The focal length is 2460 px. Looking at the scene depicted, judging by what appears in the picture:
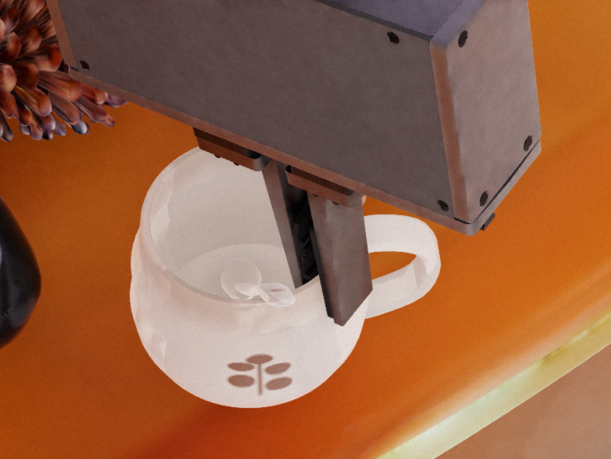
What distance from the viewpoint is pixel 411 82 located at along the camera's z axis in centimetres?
73.2

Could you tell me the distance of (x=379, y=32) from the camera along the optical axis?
72.4 centimetres

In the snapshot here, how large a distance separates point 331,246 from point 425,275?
7.9 centimetres

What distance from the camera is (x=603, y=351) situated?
120.2 cm

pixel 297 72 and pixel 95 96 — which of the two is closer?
pixel 297 72

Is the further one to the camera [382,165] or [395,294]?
[395,294]

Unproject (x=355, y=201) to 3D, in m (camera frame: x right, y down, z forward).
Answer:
(0.016, -0.009, 0.806)

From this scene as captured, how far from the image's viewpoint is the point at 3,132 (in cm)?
100.7

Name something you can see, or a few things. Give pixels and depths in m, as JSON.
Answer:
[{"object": "white spoon", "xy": [233, 277], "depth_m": 0.942}]

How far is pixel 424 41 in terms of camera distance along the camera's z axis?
715 mm

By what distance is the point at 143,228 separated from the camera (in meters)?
0.885

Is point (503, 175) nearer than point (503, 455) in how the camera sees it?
Yes

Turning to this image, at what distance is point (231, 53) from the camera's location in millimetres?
778

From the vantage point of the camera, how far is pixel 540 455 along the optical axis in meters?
1.232

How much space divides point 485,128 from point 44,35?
29.1 cm

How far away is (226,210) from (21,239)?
0.262 feet

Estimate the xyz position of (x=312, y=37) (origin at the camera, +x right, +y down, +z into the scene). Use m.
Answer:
(0.002, -0.058, 0.746)

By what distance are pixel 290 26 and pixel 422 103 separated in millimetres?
48
